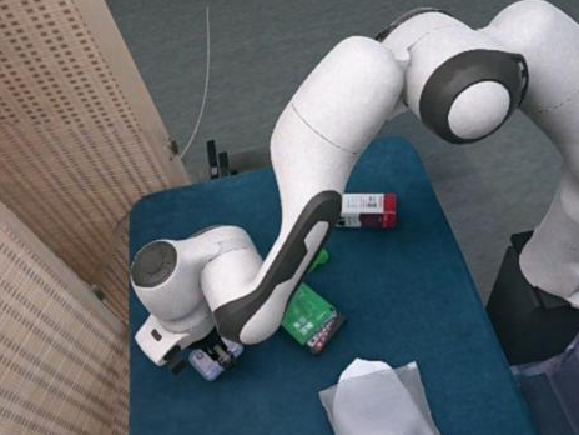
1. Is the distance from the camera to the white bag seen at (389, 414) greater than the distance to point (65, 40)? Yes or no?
No.
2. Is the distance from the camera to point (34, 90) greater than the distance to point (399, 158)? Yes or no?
No.
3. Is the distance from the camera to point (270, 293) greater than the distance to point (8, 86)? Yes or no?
No.
